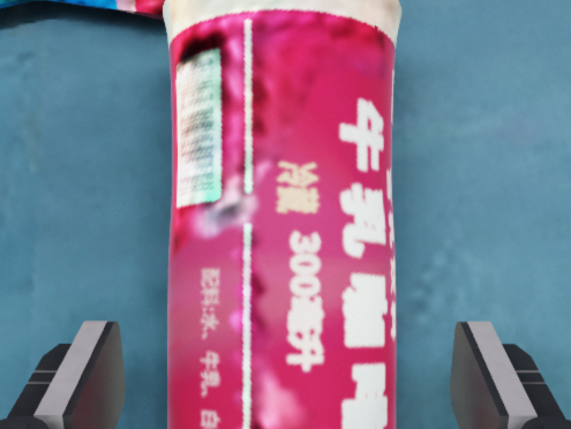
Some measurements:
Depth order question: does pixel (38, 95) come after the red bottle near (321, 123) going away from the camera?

Yep.

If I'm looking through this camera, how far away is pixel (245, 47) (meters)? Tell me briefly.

The camera is 0.159 meters from pixel (245, 47).

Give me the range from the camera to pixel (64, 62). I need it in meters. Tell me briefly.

About 0.213 meters from the camera.

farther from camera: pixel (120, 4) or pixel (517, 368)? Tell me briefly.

I think pixel (120, 4).

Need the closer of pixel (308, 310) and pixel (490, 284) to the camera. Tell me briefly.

The closer one is pixel (308, 310).

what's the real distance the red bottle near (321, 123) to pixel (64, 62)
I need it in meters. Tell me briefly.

Somewhere around 0.093 meters.

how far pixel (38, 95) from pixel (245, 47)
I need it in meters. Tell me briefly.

Roughly 0.081 meters.

